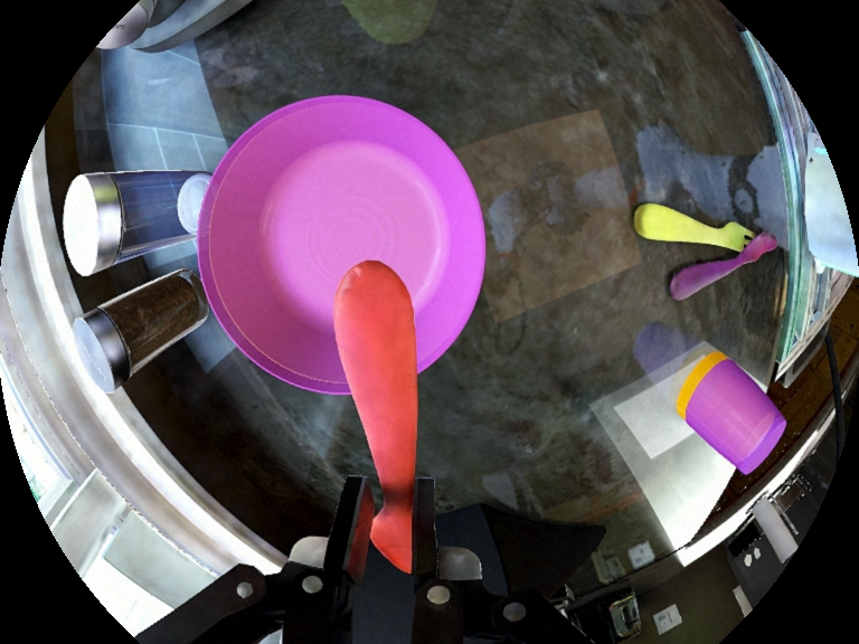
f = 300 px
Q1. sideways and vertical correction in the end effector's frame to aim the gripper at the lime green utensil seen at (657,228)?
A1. 6.1 in right and 3.6 in up

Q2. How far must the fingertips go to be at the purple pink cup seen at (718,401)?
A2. 9.9 in

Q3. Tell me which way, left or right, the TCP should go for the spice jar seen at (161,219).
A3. Left

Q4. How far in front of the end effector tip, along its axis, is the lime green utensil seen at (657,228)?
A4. 3.5 in

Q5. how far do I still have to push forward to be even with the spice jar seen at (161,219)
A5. 1.6 in

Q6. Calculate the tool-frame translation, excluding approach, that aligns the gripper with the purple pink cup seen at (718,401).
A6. 9.7 in right and 1.0 in down

